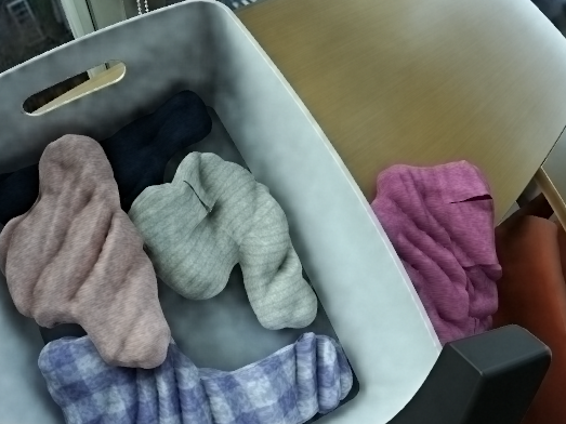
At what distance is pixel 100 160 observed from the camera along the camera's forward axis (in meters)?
0.31

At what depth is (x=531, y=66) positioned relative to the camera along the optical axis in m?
0.62

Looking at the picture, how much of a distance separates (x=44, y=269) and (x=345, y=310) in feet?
0.85

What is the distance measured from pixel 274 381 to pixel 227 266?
0.362ft

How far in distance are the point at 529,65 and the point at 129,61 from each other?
71.5 cm

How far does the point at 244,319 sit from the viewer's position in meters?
0.36

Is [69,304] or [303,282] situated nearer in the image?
[69,304]

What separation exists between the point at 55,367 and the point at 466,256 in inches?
15.62

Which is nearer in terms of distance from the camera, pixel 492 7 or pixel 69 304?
pixel 69 304

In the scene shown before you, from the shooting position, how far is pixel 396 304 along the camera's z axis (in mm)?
257

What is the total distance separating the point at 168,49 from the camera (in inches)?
12.47

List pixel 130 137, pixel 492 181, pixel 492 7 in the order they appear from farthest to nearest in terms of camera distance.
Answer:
pixel 492 7, pixel 492 181, pixel 130 137

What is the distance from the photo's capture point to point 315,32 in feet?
1.67

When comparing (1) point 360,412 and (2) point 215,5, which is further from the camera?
(1) point 360,412

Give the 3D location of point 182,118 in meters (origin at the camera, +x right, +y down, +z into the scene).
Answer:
(-0.095, -0.091, 0.353)

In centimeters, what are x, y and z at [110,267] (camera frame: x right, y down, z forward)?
(-13.2, 4.4, 27.5)

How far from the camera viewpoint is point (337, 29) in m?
0.52

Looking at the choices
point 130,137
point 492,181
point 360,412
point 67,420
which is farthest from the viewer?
point 492,181

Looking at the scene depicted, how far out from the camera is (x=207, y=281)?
0.32 metres

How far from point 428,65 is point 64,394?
2.008 ft

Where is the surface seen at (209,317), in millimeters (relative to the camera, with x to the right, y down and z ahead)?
(-68, 101, 354)

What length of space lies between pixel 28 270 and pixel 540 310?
2.039 ft

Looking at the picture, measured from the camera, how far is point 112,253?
0.28m
